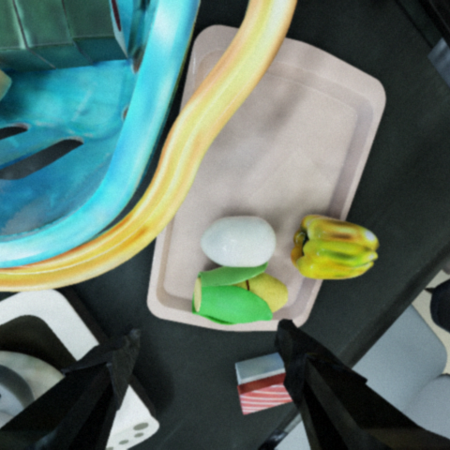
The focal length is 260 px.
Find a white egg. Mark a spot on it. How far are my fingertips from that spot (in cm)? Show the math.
Where the fingertips would meet: at (207, 333), depth ≈ 12.2 cm
White egg: at (251, 232), depth ≈ 18.0 cm
Ahead = object depth - fingertip depth = 18.0 - 12.2 = 5.8 cm
Right of the fingertips ≈ 3.0 cm
Down from the fingertips ≈ -4.6 cm
Total distance = √(ahead² + right² + down²) = √(5.8² + 3.0² + (-4.6)²) = 8.0 cm
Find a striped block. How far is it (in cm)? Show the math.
Pixel: (248, 396)
Edges: (260, 378), (268, 407)
Apparent size = √((268 - 260)² + (407 - 378)²) = 30 px
True size ≈ 2.7 cm
Distance from the camera = focal length · true size / apparent size = 260 · 2.7 / 30 = 23.4 cm
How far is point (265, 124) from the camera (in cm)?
19.5
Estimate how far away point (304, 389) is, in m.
0.096
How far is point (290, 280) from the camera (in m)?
0.238
